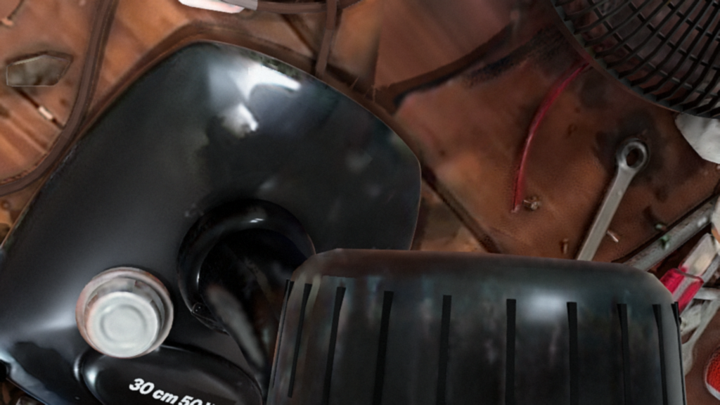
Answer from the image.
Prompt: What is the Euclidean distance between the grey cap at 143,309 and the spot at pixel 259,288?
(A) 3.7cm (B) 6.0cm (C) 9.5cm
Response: C

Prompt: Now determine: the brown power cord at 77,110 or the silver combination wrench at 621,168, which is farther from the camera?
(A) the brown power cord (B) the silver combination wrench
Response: B

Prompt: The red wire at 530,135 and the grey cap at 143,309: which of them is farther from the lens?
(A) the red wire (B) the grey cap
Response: A

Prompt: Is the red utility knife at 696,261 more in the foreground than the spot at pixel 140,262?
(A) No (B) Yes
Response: A

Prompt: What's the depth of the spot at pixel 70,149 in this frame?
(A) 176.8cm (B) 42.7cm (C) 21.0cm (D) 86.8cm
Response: B

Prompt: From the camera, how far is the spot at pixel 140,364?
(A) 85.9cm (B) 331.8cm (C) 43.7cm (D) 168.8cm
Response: C

